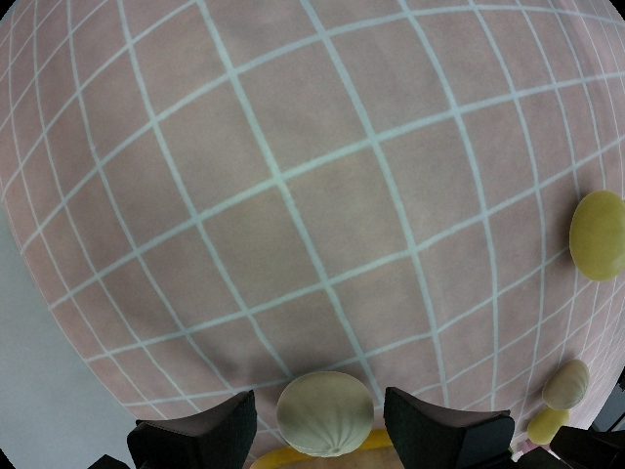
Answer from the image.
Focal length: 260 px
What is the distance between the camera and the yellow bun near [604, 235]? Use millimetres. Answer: 74 millimetres
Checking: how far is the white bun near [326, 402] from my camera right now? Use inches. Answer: 3.9 inches
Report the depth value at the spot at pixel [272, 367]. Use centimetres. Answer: 12.3 centimetres
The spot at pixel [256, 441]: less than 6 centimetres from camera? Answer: no
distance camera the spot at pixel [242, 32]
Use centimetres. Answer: 8.1 centimetres
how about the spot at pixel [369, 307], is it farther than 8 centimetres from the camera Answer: yes
